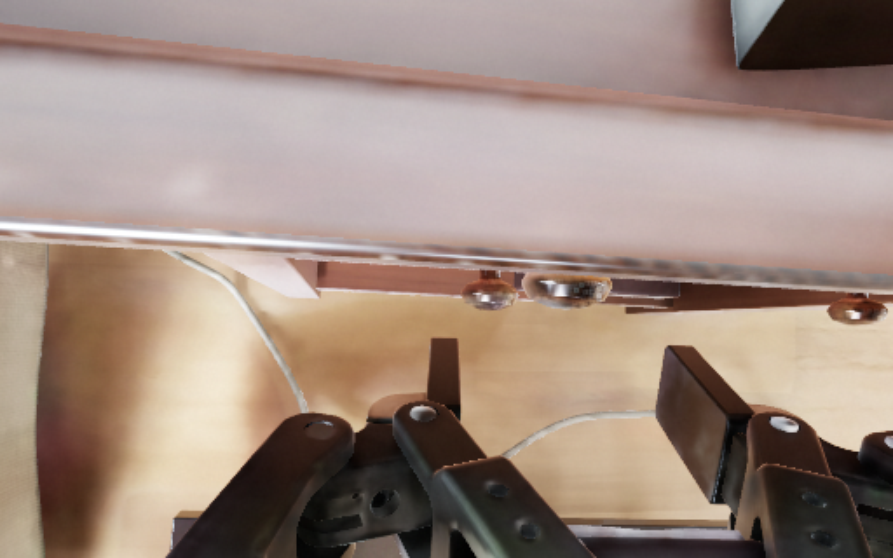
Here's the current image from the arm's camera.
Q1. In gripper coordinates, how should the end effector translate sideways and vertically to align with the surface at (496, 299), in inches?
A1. 0.3 in to the left, then 0.8 in down

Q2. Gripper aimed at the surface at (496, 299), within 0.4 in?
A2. No

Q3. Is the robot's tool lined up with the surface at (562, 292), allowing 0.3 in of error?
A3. No

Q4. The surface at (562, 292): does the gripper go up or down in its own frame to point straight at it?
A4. Up

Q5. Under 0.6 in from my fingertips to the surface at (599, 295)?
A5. No

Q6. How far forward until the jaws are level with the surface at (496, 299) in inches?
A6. 4.3 in

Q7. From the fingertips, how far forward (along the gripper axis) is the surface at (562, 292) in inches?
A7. 0.5 in

